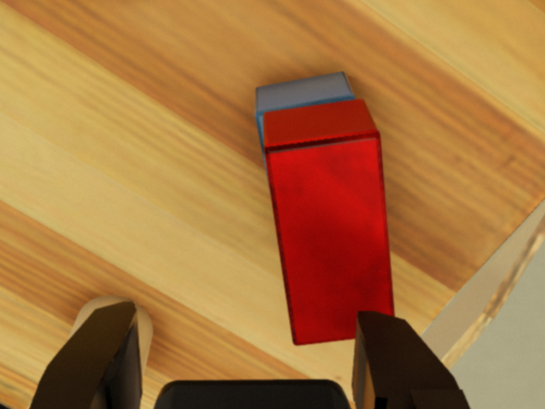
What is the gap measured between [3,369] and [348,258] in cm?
15.5

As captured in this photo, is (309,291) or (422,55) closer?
(309,291)

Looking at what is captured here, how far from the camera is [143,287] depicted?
0.272 m

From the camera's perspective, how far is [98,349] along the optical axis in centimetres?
15.9

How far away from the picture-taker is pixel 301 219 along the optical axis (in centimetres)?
19.8

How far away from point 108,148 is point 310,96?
0.237 feet

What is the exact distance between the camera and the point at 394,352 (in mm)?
166

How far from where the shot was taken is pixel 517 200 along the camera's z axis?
261 millimetres

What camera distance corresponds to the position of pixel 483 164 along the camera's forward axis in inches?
10.05

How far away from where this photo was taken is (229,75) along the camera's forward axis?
242 mm

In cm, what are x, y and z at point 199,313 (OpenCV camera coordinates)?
(-2.7, 4.0, 27.7)

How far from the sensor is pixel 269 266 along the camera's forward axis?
0.270m

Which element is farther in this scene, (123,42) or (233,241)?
(233,241)

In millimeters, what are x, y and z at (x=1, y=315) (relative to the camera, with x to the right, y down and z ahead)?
(-99, 40, 276)

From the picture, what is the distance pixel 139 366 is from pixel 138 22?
109 millimetres

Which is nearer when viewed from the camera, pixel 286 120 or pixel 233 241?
pixel 286 120

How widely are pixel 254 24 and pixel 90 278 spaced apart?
0.351 ft
